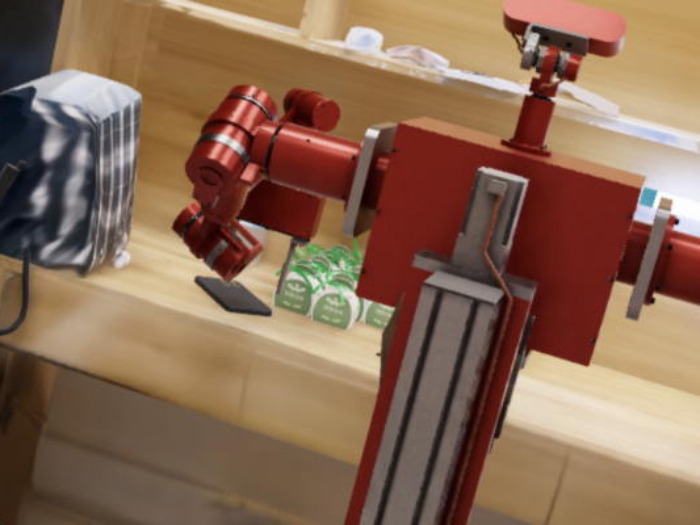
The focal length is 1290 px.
The surface at (x=439, y=273): less than 8 ft from camera?
Answer: Yes
Can you estimate how far the white packaging at (x=447, y=71) is from the surface at (x=607, y=113)? Measure in feet.
Answer: 0.9 ft
Give me the range from the camera to the white packaging at (x=447, y=71). Measure in feet.
Answer: 7.4 ft
how far the black phone at (x=230, y=294) from the surface at (x=480, y=289)
Measure in feet.
Answer: 3.0 ft
The surface at (x=480, y=289) vs the black phone at (x=230, y=294), which is nearer the lens?
Answer: The surface at (x=480, y=289)
